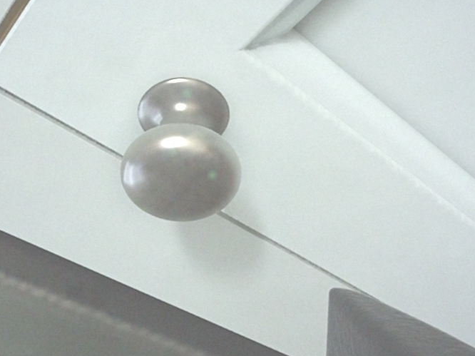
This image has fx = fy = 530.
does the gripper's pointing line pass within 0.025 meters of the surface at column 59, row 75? no
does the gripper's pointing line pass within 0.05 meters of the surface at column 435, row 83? no
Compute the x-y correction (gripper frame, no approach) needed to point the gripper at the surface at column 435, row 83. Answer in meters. 0.074 meters to the right, 0.039 meters up
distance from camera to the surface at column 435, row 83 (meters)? about 0.153 meters
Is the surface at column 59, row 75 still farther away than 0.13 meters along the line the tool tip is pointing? no
